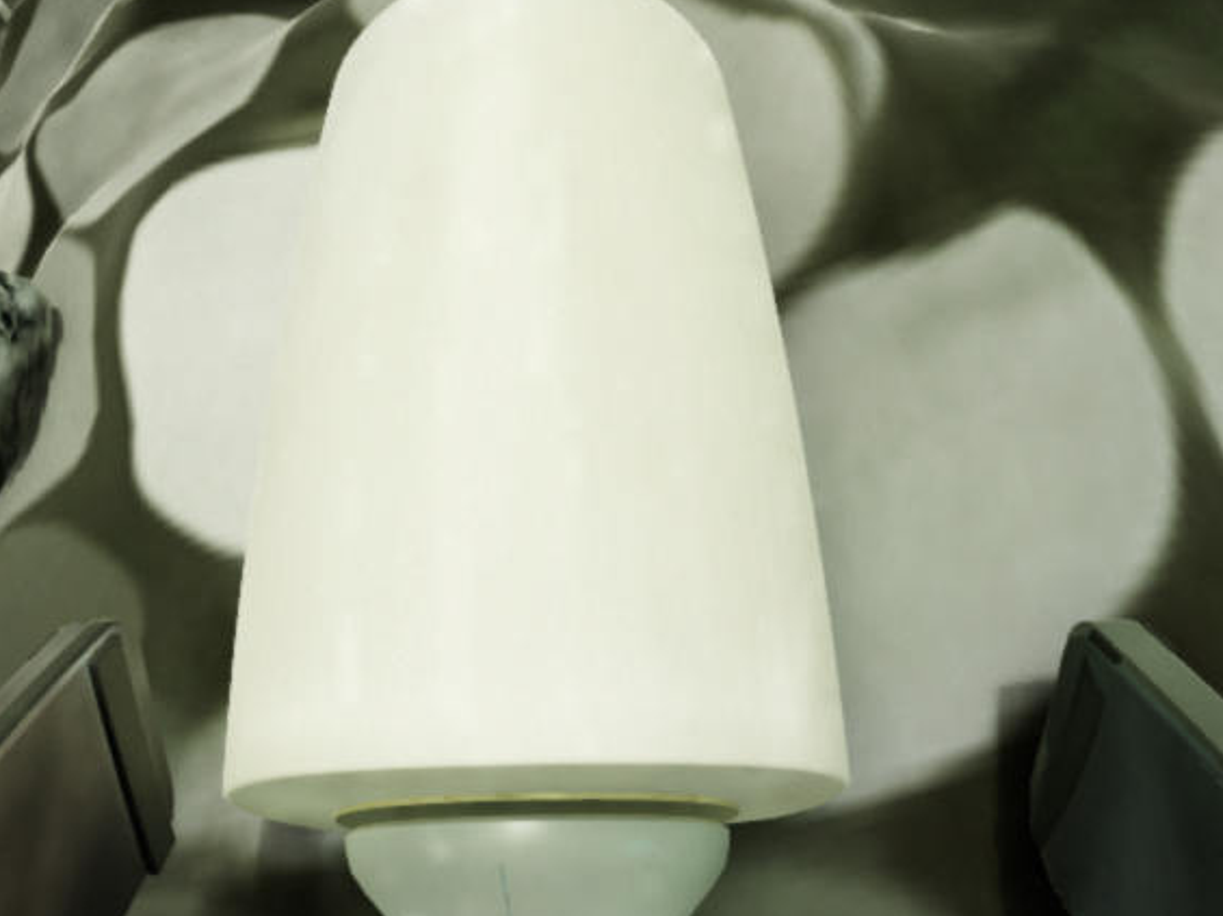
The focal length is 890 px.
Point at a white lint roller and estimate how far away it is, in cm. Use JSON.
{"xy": [589, 525], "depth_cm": 6.6}
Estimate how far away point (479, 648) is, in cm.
6.2
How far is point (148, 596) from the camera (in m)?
0.14
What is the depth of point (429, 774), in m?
0.06
